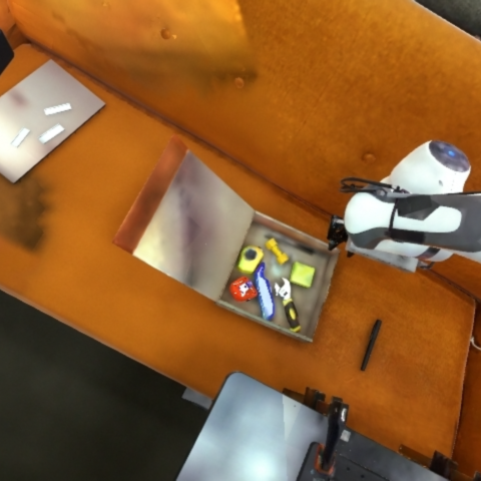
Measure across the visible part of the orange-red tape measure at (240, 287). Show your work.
True size ≈ 5.8 cm
Opposite edges: (236, 280), (250, 300)
Apparent size = √((250 − 236)² + (300 − 280)²) = 24 px
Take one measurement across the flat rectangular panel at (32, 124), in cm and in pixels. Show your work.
True size ≈ 18.2 cm
Opposite edges: (6, 93), (54, 149)
Apparent size = √((54 − 6)² + (149 − 93)²) = 74 px
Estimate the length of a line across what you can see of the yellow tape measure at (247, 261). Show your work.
True size ≈ 7.2 cm
Opposite edges: (242, 272), (255, 246)
Apparent size = √((255 − 242)² + (272 − 246)²) = 29 px
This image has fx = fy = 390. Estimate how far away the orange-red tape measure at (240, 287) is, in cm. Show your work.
Depth = focal length × true size ÷ apparent size = 390 × 5.8 ÷ 24 = 94.2 cm
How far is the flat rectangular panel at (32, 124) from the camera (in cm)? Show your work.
Depth = focal length × true size ÷ apparent size = 390 × 18.2 ÷ 74 = 95.9 cm
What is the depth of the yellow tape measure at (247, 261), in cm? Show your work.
Depth = focal length × true size ÷ apparent size = 390 × 7.2 ÷ 29 = 96.8 cm
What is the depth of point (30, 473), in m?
1.136
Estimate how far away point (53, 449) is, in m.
1.162
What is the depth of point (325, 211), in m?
1.030
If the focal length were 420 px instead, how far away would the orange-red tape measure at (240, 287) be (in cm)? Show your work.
Depth = focal length × true size ÷ apparent size = 420 × 5.8 ÷ 24 = 101.5 cm
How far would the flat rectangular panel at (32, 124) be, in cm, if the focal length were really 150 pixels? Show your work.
Depth = focal length × true size ÷ apparent size = 150 × 18.2 ÷ 74 = 36.9 cm
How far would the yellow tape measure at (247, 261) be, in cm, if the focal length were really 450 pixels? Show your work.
Depth = focal length × true size ÷ apparent size = 450 × 7.2 ÷ 29 = 111.7 cm
